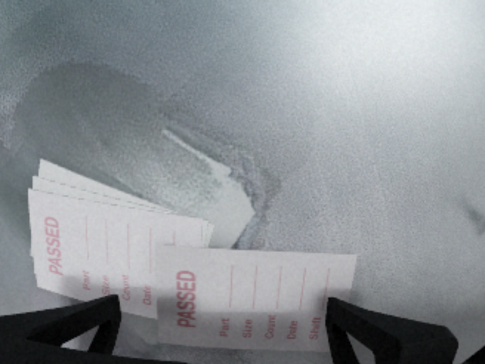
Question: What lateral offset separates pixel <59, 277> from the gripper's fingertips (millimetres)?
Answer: 88 mm to the left

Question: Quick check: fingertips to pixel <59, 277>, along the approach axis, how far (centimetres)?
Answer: approx. 1.3 cm

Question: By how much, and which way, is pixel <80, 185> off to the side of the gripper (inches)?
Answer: 2.7 in to the left

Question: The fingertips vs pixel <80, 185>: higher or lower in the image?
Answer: lower

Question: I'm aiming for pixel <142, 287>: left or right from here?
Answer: left

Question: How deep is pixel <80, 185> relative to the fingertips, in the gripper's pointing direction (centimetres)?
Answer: approx. 1.5 cm

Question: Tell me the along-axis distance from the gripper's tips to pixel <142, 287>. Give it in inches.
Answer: approx. 0.3 in

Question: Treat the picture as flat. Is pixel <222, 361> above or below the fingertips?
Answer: below

